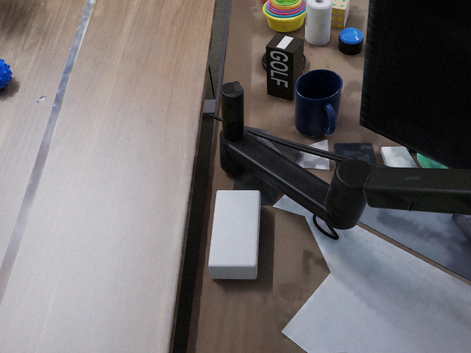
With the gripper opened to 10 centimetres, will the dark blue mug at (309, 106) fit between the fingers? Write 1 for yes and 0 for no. 1
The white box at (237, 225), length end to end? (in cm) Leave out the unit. 14.5
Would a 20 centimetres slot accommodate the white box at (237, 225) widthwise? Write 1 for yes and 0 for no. 1
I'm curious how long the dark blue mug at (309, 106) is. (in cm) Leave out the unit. 11.9
